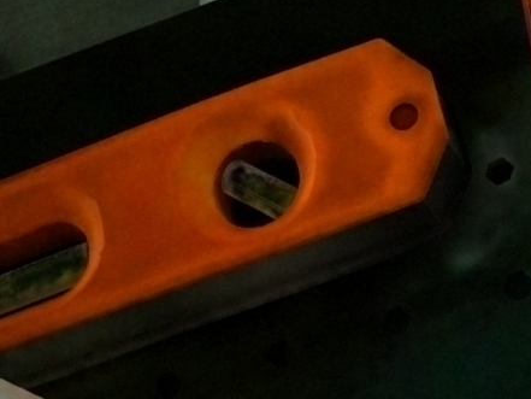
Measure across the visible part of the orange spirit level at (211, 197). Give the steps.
Actual size ~ 4.3 cm
Endpoints: (180, 109), (251, 308)
Size in the image = sqrt((251 - 180)**2 + (308 - 109)**2) = 211 px
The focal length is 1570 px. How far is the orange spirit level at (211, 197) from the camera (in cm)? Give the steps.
Distance = focal length * actual size / size in the image = 1570 * 4.3 / 211 = 32.0 cm
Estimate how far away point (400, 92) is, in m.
0.309
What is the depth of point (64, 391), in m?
0.328
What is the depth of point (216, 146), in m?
0.320
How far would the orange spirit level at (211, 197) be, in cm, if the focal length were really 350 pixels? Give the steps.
Distance = focal length * actual size / size in the image = 350 * 4.3 / 211 = 7.1 cm
